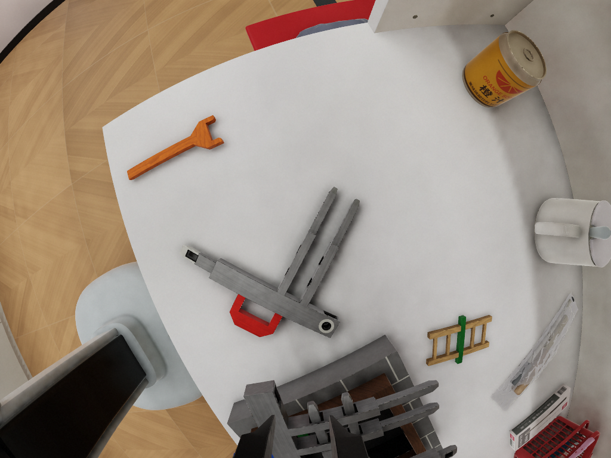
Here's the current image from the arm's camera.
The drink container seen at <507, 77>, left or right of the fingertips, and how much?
right: 0.204m
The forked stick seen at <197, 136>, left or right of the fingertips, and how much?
left: 0.105m
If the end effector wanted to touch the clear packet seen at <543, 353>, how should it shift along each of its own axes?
right: 0.351m, down: 0.052m, forward: 0.141m
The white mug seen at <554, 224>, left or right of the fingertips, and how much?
right: 0.269m
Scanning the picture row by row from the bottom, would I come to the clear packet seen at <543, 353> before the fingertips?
no
